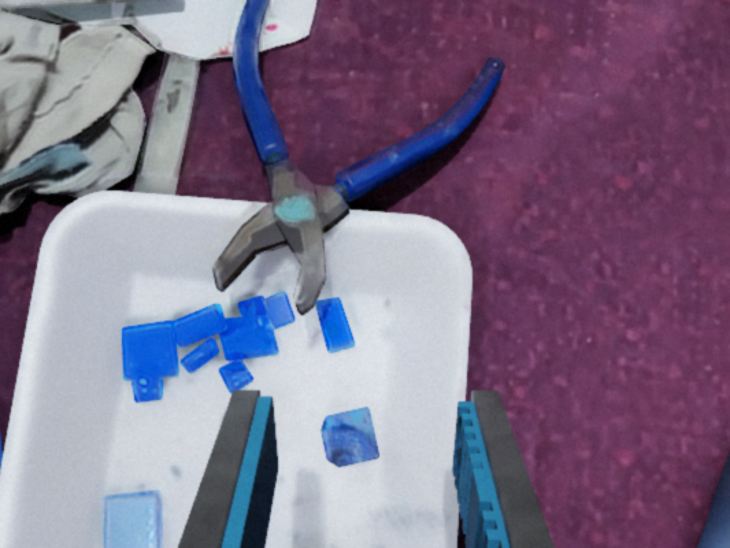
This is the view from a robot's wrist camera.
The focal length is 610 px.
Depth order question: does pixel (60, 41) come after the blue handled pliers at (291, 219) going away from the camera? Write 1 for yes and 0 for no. 1
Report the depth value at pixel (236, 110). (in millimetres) 258
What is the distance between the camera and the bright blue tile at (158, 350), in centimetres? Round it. 23
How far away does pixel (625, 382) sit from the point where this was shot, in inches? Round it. 9
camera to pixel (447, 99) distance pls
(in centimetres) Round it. 26
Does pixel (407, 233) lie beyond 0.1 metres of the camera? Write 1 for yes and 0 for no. 1
